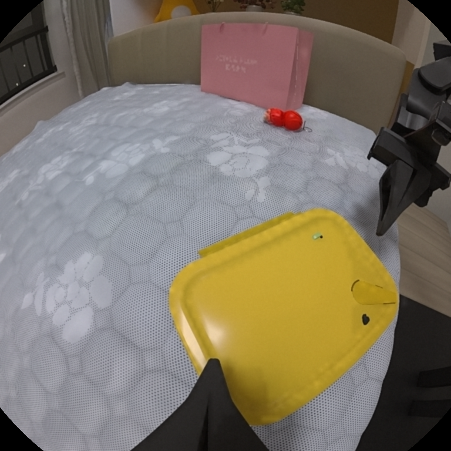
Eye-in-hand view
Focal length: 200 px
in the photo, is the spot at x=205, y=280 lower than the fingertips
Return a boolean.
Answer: False
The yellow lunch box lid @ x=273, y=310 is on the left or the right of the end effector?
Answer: right
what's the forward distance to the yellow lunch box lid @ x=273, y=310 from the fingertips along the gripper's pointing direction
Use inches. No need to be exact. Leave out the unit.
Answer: 2
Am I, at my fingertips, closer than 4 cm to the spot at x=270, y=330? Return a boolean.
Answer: False
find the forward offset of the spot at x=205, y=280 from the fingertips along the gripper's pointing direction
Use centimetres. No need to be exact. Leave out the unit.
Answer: 7
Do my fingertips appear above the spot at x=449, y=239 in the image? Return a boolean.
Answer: False
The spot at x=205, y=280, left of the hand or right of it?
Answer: left
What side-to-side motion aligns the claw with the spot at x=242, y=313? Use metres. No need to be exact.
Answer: 0.02 right
